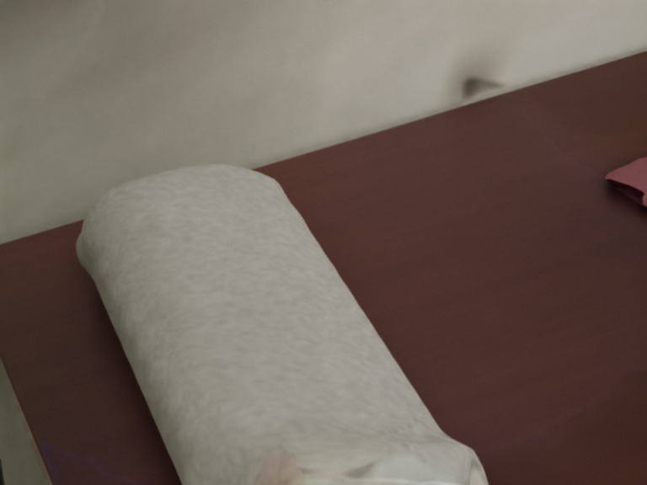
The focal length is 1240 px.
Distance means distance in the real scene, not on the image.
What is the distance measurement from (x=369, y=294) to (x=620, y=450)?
19.1 centimetres

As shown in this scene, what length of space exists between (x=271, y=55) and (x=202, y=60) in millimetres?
53

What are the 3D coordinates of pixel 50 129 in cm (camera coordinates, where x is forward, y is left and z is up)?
(83.7, 18.5, 7.7)

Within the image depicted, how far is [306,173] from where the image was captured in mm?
891

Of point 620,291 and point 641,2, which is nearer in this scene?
point 620,291

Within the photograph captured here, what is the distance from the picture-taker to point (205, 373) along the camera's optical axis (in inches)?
23.89

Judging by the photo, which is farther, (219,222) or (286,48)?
(286,48)

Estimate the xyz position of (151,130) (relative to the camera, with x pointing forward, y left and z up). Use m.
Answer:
(0.873, 0.122, 0.079)

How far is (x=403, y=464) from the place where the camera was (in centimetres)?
53.3

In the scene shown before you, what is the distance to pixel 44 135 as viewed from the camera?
0.84 meters

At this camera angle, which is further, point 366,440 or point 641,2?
point 641,2

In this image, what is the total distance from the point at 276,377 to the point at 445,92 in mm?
434

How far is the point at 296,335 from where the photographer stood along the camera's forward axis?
24.37 inches

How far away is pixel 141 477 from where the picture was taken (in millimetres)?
662

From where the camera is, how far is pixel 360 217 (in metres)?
0.84

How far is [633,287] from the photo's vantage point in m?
0.77

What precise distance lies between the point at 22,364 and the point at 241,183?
170 mm
